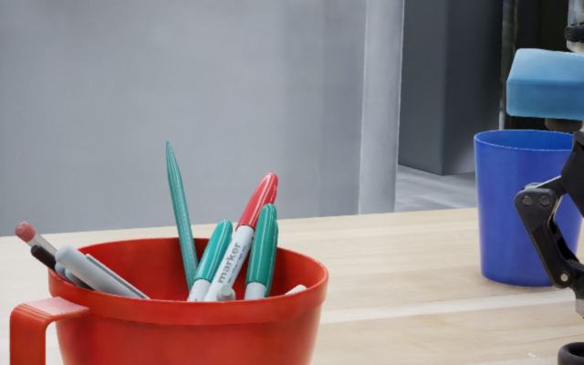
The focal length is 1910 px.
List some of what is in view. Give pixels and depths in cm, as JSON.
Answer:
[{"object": "pale grey pen", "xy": [94, 274], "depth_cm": 89.6}, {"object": "marker", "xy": [223, 277], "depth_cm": 97.2}, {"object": "dark green writing utensil", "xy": [174, 173], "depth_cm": 104.0}]

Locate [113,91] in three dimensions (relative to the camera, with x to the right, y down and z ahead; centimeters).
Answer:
(-22.5, -11.4, 240.9)

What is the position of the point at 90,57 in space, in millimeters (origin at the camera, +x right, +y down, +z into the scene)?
(-253, -158, 2404)

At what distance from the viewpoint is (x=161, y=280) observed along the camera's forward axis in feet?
3.342

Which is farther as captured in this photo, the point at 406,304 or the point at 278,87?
the point at 278,87

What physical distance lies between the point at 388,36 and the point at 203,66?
236mm

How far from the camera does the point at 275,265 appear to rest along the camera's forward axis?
3.297 feet

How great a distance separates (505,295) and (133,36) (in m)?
1.214

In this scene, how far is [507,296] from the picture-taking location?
1251 mm

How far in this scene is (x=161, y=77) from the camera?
2396mm

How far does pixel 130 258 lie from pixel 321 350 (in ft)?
0.504

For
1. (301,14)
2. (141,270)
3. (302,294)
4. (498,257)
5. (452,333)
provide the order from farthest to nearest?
(301,14) > (498,257) > (452,333) > (141,270) > (302,294)

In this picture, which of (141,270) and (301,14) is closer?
(141,270)

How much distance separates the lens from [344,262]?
132.8 centimetres

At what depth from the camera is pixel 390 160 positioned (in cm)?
236.9

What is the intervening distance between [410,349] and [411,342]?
1.6 cm

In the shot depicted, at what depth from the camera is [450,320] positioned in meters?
1.185

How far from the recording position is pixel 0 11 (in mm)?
2410
